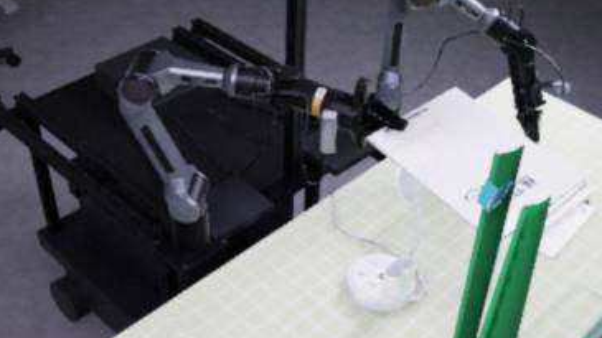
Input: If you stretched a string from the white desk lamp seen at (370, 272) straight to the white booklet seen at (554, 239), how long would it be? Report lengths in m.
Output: 0.4m
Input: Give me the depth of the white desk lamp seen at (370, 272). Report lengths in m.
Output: 1.7m
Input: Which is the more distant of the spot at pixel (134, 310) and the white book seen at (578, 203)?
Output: The spot at pixel (134, 310)
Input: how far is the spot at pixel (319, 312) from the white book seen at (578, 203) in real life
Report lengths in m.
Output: 0.7m
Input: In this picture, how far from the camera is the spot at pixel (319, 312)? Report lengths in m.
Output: 1.6m
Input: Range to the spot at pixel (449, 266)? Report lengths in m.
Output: 1.7m
